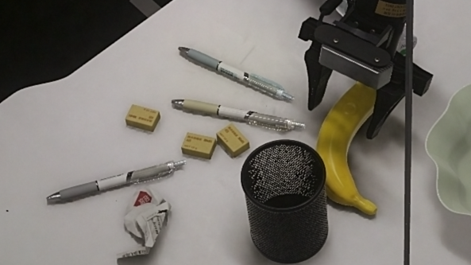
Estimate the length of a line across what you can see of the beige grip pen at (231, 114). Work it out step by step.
Real size ≈ 14.9 cm
Edges: (171, 103), (304, 128)
Size in the image = sqrt((304 - 171)^2 + (128 - 103)^2) = 135 px
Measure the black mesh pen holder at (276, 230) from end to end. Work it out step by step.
Real size ≈ 13.0 cm
Edges: (281, 139), (287, 264)
Size in the image = sqrt((287 - 281)^2 + (264 - 139)^2) = 125 px
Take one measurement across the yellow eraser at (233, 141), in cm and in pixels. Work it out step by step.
Real size ≈ 3.4 cm
Edges: (222, 129), (243, 152)
Size in the image = sqrt((243 - 222)^2 + (152 - 129)^2) = 31 px
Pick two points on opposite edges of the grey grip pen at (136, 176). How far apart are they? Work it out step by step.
Real size ≈ 15.1 cm
Edges: (46, 200), (186, 164)
Size in the image = sqrt((186 - 46)^2 + (200 - 164)^2) = 145 px
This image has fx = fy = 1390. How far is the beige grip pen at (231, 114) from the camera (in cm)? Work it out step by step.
Distance from the camera = focal length * real size / size in the image = 1390 * 14.9 / 135 = 153.4 cm
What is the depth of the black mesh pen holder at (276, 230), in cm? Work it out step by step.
Distance from the camera = focal length * real size / size in the image = 1390 * 13.0 / 125 = 144.6 cm
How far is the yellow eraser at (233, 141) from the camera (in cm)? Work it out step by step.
Distance from the camera = focal length * real size / size in the image = 1390 * 3.4 / 31 = 152.5 cm
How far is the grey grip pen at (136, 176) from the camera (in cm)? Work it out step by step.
Distance from the camera = focal length * real size / size in the image = 1390 * 15.1 / 145 = 144.8 cm
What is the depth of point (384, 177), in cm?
145.8
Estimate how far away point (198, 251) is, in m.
1.417
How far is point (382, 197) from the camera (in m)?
1.443
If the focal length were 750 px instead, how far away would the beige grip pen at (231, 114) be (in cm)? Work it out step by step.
Distance from the camera = focal length * real size / size in the image = 750 * 14.9 / 135 = 82.8 cm
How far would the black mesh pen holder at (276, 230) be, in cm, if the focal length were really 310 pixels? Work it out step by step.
Distance from the camera = focal length * real size / size in the image = 310 * 13.0 / 125 = 32.2 cm
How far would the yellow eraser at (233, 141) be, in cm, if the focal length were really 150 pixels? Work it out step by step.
Distance from the camera = focal length * real size / size in the image = 150 * 3.4 / 31 = 16.5 cm
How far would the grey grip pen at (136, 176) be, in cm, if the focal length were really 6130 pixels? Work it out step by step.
Distance from the camera = focal length * real size / size in the image = 6130 * 15.1 / 145 = 638.4 cm
